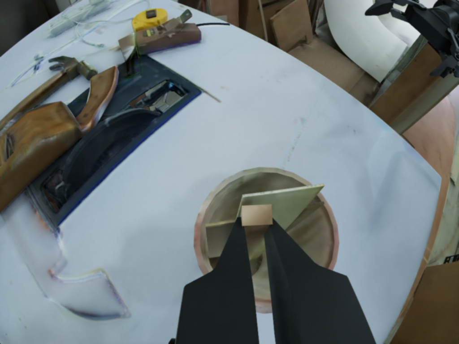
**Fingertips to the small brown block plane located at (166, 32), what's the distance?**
About 34.0 cm

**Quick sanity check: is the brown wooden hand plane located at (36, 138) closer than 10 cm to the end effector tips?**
Nope

